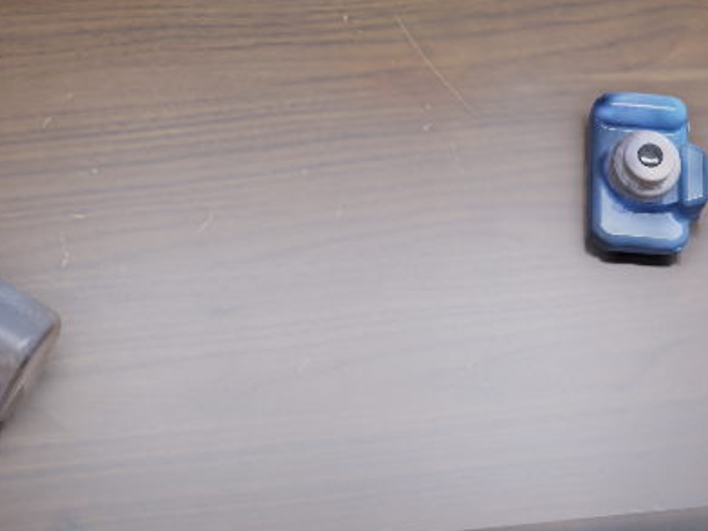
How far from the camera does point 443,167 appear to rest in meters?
1.311

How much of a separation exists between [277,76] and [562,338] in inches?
7.92

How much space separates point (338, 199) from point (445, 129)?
0.070m

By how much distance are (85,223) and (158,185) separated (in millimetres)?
42

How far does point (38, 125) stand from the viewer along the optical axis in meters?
1.292

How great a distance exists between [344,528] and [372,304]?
4.60 inches

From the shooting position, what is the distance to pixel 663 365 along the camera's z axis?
1289 mm

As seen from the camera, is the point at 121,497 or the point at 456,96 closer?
the point at 121,497

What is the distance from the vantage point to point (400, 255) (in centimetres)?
129.2

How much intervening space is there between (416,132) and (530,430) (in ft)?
0.551

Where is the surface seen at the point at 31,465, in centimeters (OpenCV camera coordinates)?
(-15.7, 9.7, 123.4)

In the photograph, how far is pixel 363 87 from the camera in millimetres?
1320

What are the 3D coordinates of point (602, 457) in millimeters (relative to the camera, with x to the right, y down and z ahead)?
(124, 96, 1269)

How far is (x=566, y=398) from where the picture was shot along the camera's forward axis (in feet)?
4.191

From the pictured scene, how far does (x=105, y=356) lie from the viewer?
125.6 cm

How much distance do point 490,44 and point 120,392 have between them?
0.274m

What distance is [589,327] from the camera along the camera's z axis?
1.291 metres

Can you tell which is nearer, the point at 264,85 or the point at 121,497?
the point at 121,497

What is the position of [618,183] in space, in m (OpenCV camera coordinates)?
(0.134, -0.042, 1.281)

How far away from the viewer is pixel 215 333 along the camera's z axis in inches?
49.88

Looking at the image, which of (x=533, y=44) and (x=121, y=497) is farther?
(x=533, y=44)
